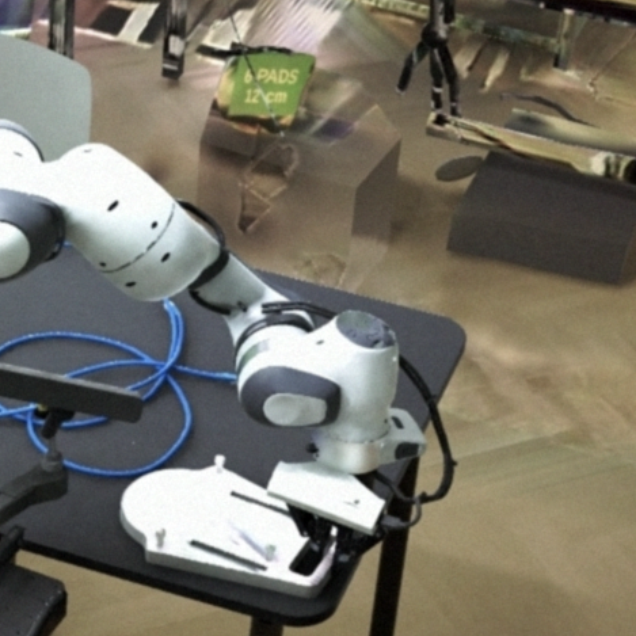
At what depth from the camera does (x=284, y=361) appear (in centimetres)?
233.0

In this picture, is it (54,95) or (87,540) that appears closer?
(87,540)

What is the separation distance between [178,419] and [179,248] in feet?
1.964

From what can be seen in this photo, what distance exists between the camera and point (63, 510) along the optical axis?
2604 mm

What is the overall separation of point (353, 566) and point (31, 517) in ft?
1.307

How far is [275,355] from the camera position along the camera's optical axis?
2336 millimetres

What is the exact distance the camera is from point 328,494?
2.380 m

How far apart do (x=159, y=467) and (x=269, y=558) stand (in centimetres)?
24.3

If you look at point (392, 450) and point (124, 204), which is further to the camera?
point (392, 450)

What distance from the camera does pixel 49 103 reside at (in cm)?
347.4

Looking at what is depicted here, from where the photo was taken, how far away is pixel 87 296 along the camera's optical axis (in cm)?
300.1

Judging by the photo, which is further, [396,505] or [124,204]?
[396,505]

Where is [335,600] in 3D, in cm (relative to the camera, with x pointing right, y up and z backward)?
(2.1, -33.5, -251.0)

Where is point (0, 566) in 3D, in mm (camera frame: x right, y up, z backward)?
(-371, -290, -2464)

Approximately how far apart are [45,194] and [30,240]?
0.195 feet

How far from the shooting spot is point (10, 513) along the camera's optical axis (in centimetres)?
237.4

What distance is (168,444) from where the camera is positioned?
273.4 centimetres
